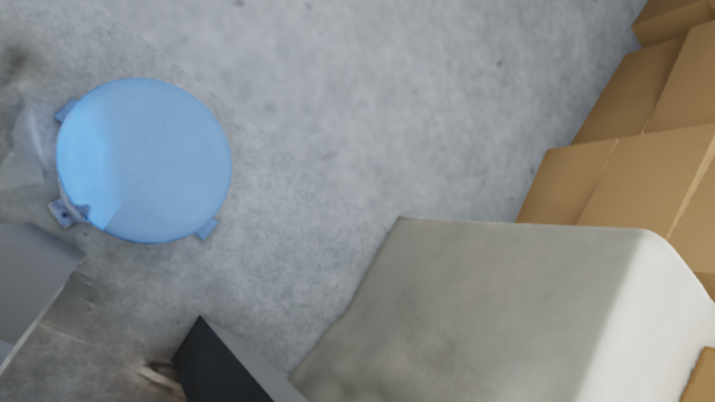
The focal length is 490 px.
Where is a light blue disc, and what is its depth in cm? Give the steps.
Position in the image: (112, 146)
Opposite edges: (135, 242), (148, 77)
Span in pixels = √((148 - 135)² + (242 - 77)²) = 166 px
True span ≈ 32.0 cm
Depth = focal length × true span / span in pixels = 490 × 32.0 / 166 = 94.5 cm
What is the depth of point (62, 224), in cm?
116.6
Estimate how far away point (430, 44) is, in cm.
158.9
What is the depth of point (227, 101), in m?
1.32
